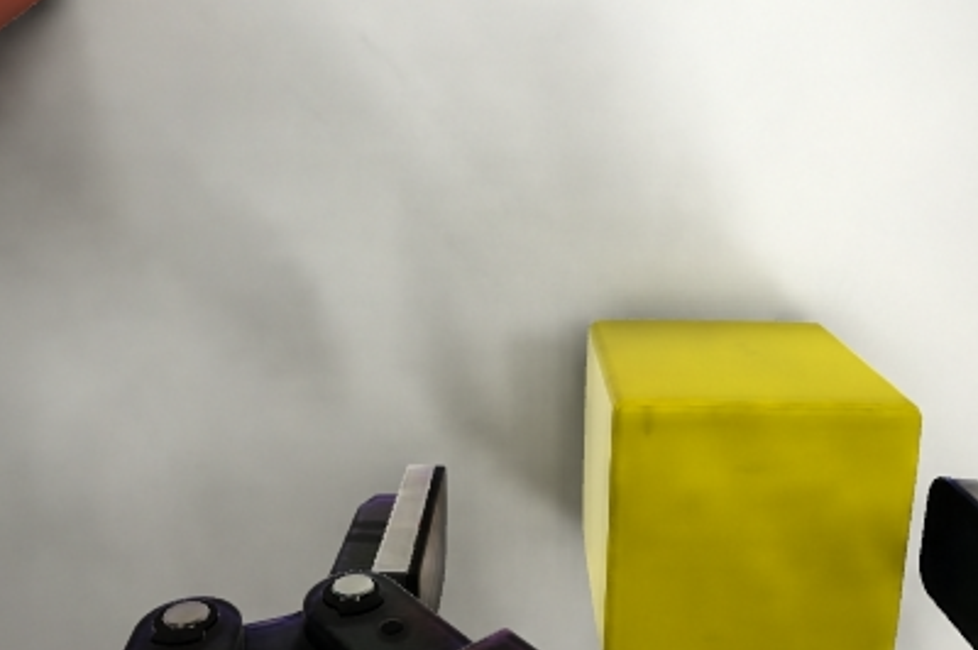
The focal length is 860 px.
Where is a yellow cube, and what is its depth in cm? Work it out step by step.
Position in the image: (710, 521)
Endpoints: (584, 500), (914, 500)
Size in pixels = 914 - 584 = 330 px
True size ≈ 5.7 cm
Distance from the camera = focal length * true size / size in pixels = 860 * 5.7 / 330 = 14.9 cm
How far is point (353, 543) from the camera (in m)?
0.128
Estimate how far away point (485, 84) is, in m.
0.170
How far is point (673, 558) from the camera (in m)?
0.139
